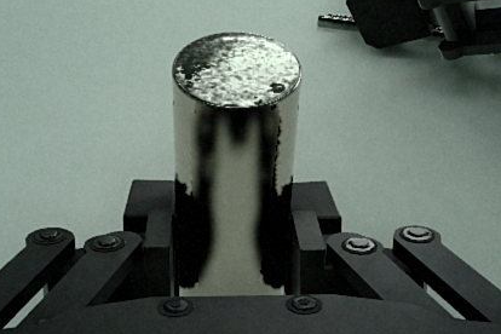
In camera coordinates, the cotter pin at pixel [329, 18] has a depth of 256 mm.
For the fingers to line up with the cotter pin at pixel [329, 18], the hand should shift 31 mm to the right.
